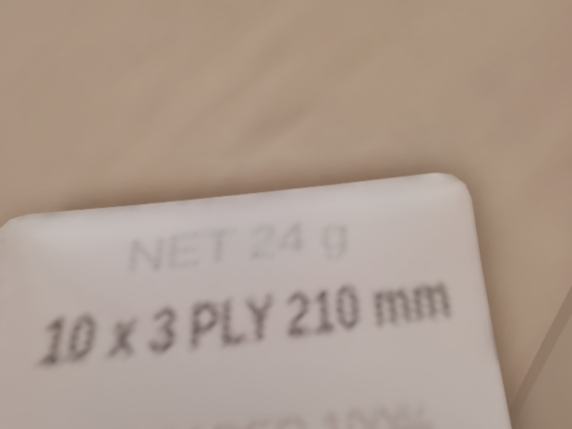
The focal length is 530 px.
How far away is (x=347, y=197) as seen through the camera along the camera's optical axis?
0.110 meters

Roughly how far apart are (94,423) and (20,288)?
3.0 cm

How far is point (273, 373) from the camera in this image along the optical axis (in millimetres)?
95

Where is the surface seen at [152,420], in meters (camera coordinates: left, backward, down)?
(0.023, -0.091, 0.035)

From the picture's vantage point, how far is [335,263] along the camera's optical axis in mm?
104

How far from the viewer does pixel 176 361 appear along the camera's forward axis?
9.6cm

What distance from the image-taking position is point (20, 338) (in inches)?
3.86

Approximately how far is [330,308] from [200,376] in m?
0.027

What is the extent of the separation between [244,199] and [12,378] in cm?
5.3

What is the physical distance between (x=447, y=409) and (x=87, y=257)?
0.242ft

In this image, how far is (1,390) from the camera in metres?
0.094

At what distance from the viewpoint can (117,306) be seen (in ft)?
0.331

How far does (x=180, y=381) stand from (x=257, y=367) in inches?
0.54

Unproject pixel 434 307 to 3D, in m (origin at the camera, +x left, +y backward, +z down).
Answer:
(-0.029, -0.100, 0.018)

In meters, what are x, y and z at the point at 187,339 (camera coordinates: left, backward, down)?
(0.018, -0.098, 0.023)

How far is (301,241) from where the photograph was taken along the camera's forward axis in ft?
0.349

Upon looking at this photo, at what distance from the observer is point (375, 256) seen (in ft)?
0.343

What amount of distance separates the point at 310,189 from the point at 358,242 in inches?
0.60
